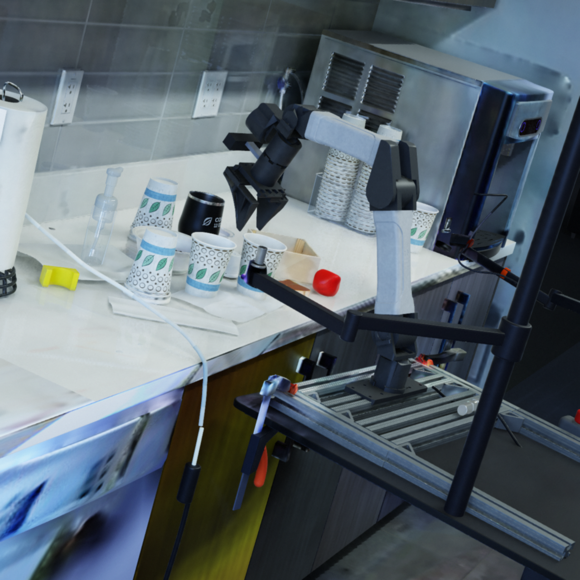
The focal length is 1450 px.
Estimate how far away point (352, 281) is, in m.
3.211
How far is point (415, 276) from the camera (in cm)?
340.9
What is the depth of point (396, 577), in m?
3.854
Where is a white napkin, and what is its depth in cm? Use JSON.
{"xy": [230, 306], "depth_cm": 276.8}
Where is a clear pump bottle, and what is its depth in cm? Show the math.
Position in the image: (95, 224)
Edges: (90, 265), (104, 210)
Size in pixels = √((104 − 90)² + (265 − 210)²) = 57 px
True size ≈ 10.9 cm
Distance = focal length × true size ÷ size in pixels = 1450 × 10.9 ÷ 57 = 277.3 cm
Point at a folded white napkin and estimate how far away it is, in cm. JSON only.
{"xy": [180, 318], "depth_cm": 260.0}
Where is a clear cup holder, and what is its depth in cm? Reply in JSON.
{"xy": [349, 199], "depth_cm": 367.6}
